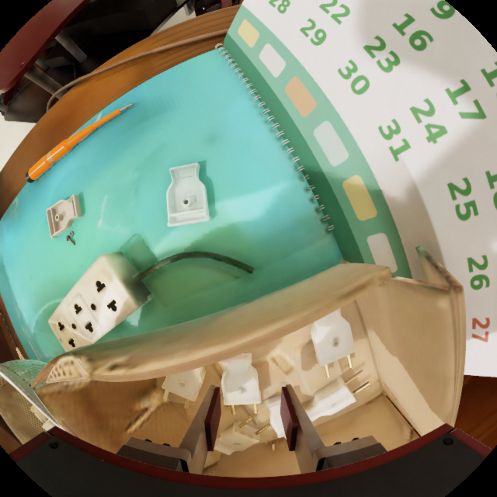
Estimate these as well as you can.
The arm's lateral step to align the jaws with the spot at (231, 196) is 13 millimeters to the left.
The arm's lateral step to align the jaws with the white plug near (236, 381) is 10 millimeters to the left.
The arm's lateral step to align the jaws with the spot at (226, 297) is 17 millimeters to the left.
